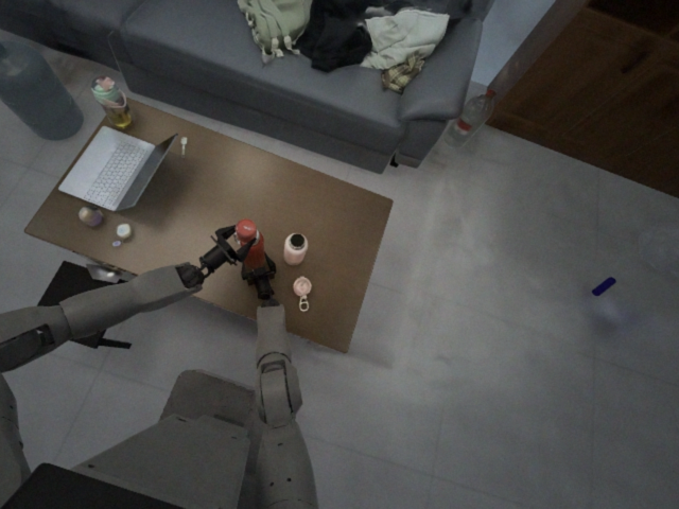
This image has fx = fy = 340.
For this image, determine the depth of the clear bottle at (115, 100).
124 cm
Which is closer: the silver laptop at (124, 176), the white garment at (420, 38)?
the silver laptop
quick check: the checked cloth at (413, 67) or the pink bottle at (294, 241) closer to cam?
the pink bottle
What's the depth to the big water jug at (33, 101)?
148 cm
